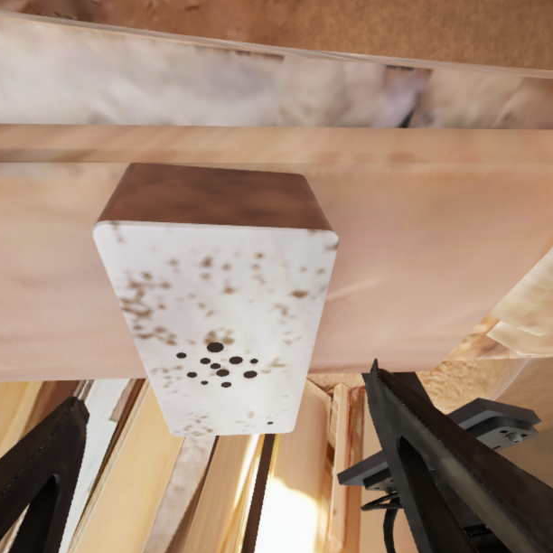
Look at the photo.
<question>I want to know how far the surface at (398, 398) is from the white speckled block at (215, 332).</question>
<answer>~0.056 m</answer>
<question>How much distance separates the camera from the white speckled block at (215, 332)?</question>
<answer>~0.096 m</answer>
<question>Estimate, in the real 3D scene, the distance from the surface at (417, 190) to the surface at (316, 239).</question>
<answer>~0.060 m</answer>
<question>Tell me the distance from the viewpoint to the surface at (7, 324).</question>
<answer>~0.126 m</answer>
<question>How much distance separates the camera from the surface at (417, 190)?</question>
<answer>~0.115 m</answer>
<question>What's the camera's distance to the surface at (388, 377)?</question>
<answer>~0.098 m</answer>
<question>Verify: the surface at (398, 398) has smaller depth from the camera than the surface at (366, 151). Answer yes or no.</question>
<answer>Yes</answer>
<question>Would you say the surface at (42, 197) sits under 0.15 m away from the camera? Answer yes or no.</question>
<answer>Yes</answer>
